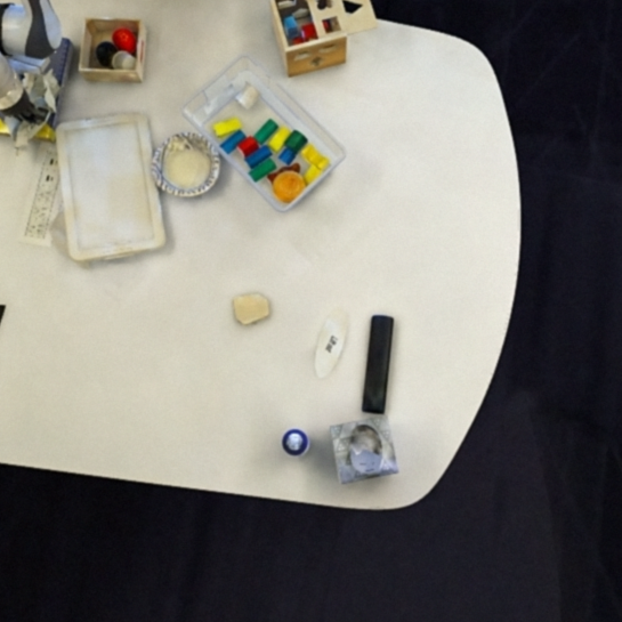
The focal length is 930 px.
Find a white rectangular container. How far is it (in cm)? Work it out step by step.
Location: (112, 155)
Edges: (61, 194), (154, 180)
Apparent size = √((154 - 61)² + (194 - 180)²) = 94 px
Real size ≈ 20.1 cm
Distance = focal length · real size / apparent size = 930 · 20.1 / 94 = 198.9 cm
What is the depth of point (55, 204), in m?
2.066
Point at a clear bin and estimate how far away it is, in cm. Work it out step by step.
Location: (210, 101)
Edges: (211, 79), (315, 184)
Apparent size = √((315 - 211)² + (184 - 79)²) = 148 px
Real size ≈ 33.0 cm
Distance = focal length · real size / apparent size = 930 · 33.0 / 148 = 207.4 cm
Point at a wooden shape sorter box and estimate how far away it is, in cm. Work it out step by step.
Location: (341, 26)
Edges: (276, 37), (373, 12)
Apparent size = √((373 - 276)² + (37 - 12)²) = 100 px
Real size ≈ 22.3 cm
Distance = focal length · real size / apparent size = 930 · 22.3 / 100 = 207.4 cm
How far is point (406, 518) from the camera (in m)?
2.601
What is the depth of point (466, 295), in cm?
201.8
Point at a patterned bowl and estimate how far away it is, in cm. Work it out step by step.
Location: (199, 162)
Edges: (163, 143), (208, 189)
Apparent size = √((208 - 163)² + (189 - 143)²) = 64 px
Real size ≈ 14.8 cm
Distance = focal length · real size / apparent size = 930 · 14.8 / 64 = 215.1 cm
